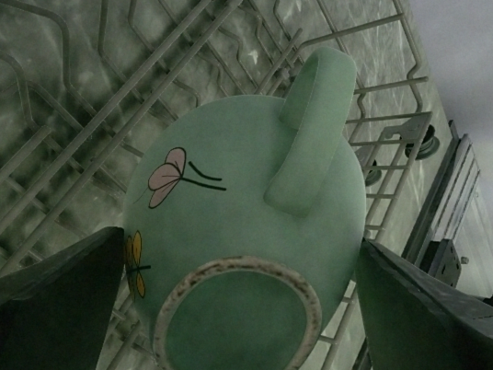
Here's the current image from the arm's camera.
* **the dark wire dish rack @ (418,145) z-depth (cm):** 34.8
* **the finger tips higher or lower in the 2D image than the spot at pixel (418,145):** lower
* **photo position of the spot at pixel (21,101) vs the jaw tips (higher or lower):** higher
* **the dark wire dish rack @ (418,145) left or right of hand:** right
